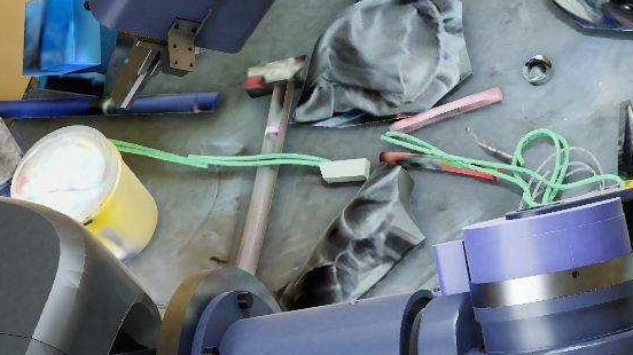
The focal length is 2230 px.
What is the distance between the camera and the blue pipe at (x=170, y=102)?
2.23 metres.
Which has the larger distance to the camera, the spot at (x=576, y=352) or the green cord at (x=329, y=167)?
The green cord at (x=329, y=167).
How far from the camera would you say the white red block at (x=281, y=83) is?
2.17 metres.
